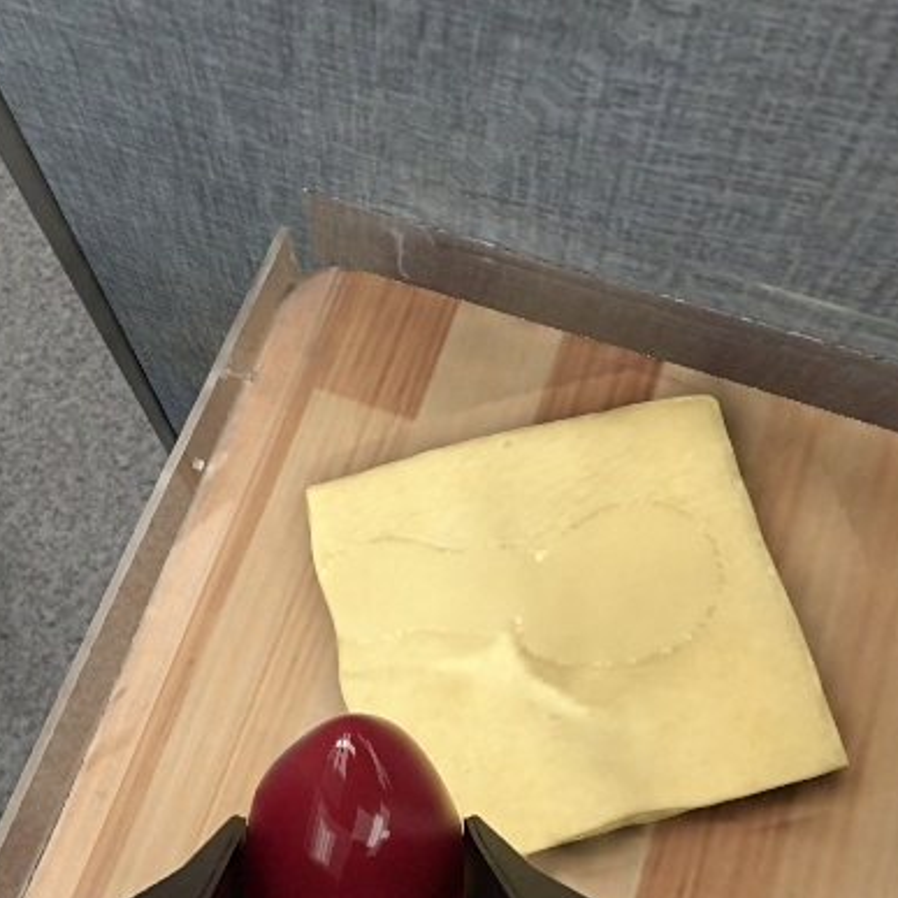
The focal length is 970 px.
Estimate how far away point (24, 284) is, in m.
0.99
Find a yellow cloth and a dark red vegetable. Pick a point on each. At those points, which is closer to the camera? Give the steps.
Yellow cloth: pixel (597, 613), depth: about 24.8 cm
Dark red vegetable: pixel (360, 836), depth: about 14.9 cm
Comparison: 14.9 < 24.8
Closer: dark red vegetable
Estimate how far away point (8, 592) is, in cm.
89.0
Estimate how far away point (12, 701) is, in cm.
85.9
